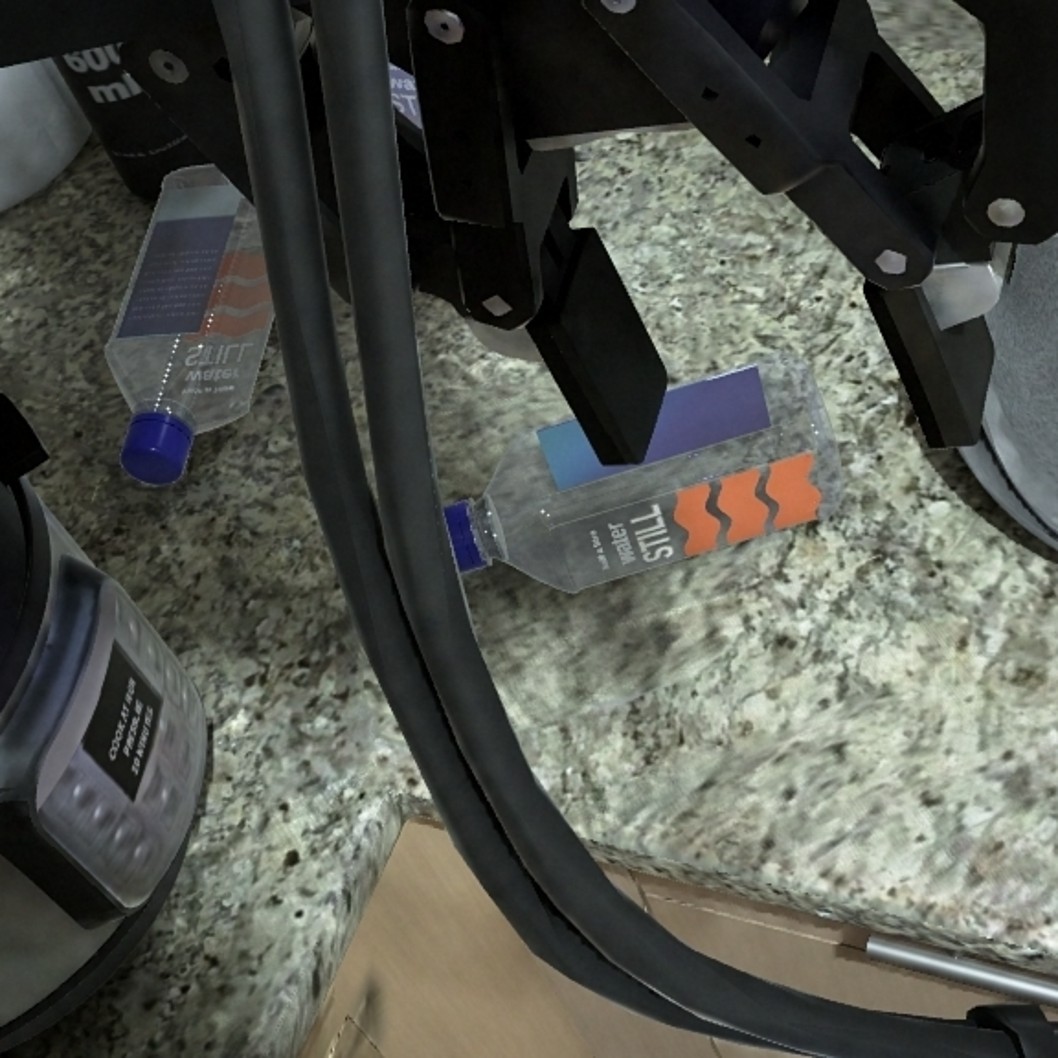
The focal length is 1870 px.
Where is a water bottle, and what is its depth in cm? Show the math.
Pixel: (559, 502)
Edges: (474, 534), (831, 425)
Apparent size = √((831 − 474)² + (534 − 425)²) = 373 px
Physical size ≈ 16.3 cm
Depth = focal length × physical size / apparent size = 1870 × 16.3 / 373 = 81.7 cm
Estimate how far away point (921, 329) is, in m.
0.277
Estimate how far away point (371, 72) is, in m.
0.104
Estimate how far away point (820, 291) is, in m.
0.919
